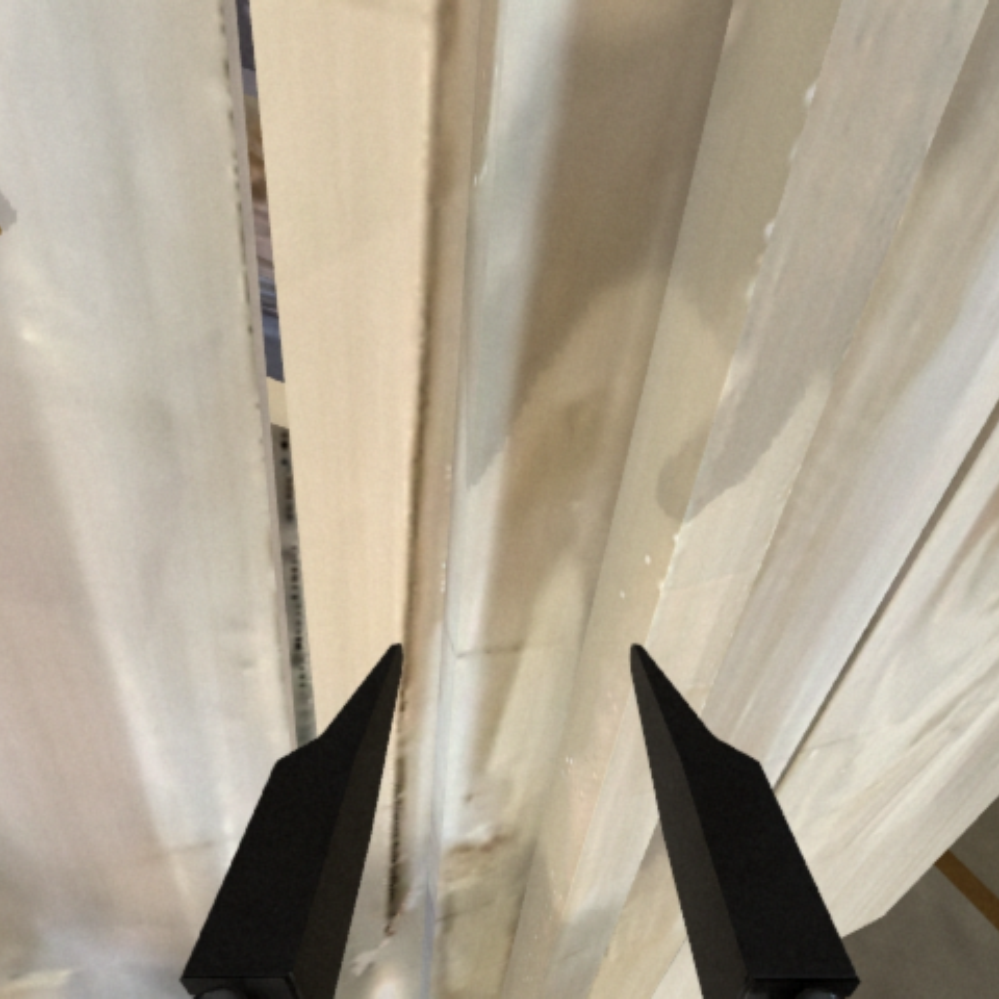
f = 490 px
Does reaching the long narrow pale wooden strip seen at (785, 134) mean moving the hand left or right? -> Right.
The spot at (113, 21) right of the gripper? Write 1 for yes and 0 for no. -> 0
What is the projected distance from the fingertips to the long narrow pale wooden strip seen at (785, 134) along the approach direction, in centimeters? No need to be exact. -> About 3 centimeters.
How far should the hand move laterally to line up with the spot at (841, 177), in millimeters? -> Right by 65 millimeters.
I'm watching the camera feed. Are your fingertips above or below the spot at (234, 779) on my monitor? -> Above.
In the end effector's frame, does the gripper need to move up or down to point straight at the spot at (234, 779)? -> Down.
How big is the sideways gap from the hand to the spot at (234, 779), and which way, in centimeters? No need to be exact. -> Left by 11 centimeters.
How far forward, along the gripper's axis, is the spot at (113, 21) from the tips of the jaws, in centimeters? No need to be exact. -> About 4 centimeters.
